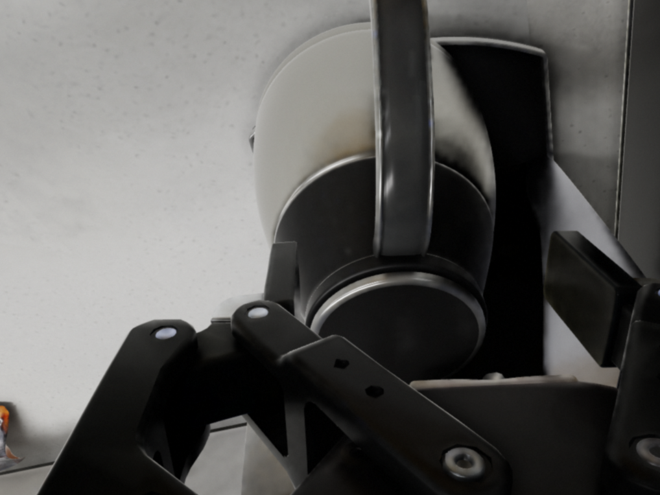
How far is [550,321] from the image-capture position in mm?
288

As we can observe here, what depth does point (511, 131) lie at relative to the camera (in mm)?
408

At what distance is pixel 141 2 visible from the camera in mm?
350

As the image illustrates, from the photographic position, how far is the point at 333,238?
0.253 m

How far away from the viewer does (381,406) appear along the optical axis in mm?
83

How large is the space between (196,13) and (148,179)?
136mm

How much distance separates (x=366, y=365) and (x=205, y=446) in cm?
61.8

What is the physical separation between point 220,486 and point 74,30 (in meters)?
0.473

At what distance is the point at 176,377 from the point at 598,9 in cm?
37.3

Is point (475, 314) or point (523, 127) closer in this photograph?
point (475, 314)

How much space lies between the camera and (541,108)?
0.397 meters

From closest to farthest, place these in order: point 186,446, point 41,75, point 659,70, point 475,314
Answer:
point 186,446 < point 475,314 < point 659,70 < point 41,75

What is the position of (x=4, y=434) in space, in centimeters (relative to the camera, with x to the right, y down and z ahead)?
(-36.4, 21.0, 62.0)

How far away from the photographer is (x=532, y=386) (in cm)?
9.8

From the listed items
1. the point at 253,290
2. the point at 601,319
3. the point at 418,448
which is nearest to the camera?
the point at 418,448

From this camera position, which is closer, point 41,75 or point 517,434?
point 517,434

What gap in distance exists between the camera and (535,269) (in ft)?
1.377

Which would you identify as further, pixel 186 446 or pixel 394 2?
pixel 394 2

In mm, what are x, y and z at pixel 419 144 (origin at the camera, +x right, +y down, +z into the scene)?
(34, -39, 214)

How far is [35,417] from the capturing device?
2.099ft

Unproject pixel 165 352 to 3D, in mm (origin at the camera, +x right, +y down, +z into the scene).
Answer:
(-31, 20, 104)

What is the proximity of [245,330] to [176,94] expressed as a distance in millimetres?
318
